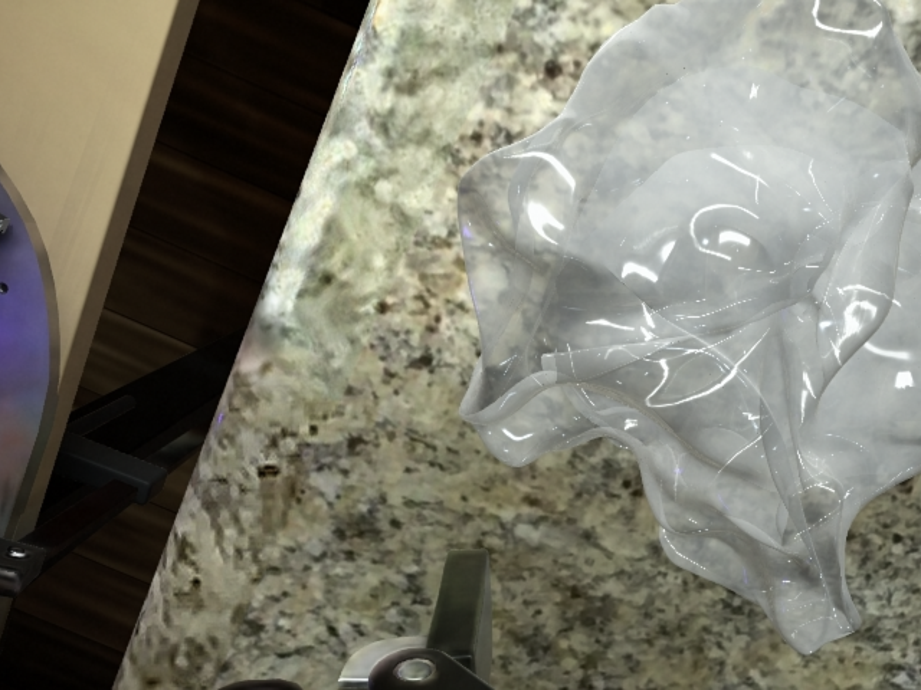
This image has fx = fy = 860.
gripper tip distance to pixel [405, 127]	214 millimeters
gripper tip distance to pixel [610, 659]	210 millimeters
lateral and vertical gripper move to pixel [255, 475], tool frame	150 millimeters to the left and 43 millimeters down
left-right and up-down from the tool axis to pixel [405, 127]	85 millimeters to the left and 94 millimeters up
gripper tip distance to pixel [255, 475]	233 millimeters
